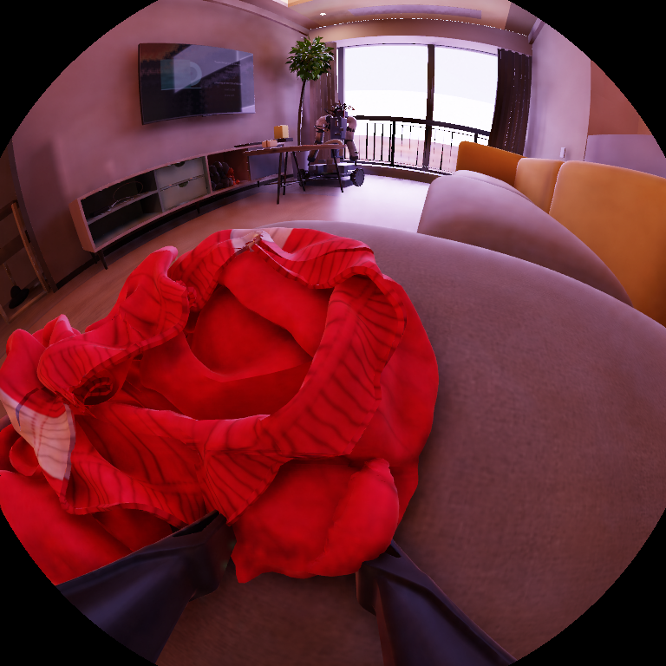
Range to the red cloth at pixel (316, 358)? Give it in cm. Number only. 5.0
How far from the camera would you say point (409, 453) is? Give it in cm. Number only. 6.7
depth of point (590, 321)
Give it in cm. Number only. 12.2
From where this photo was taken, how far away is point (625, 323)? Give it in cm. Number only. 12.2
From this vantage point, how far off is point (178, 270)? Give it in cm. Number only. 9.1
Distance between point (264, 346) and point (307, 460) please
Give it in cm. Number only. 4.2
